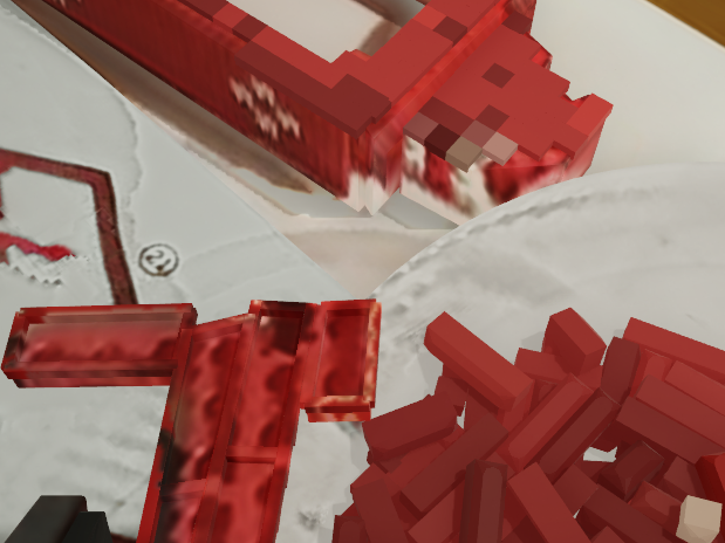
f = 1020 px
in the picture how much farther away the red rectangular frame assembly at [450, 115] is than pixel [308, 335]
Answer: 8.7 centimetres
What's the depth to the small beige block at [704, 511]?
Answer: 16.0 centimetres
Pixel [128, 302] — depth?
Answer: 20.0 centimetres
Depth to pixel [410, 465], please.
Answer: 17.5 centimetres
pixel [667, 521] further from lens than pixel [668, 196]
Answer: no
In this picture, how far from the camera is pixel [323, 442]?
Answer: 17.3 centimetres
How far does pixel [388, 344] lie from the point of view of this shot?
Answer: 18.3 centimetres
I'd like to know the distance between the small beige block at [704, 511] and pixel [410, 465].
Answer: 4.9 centimetres
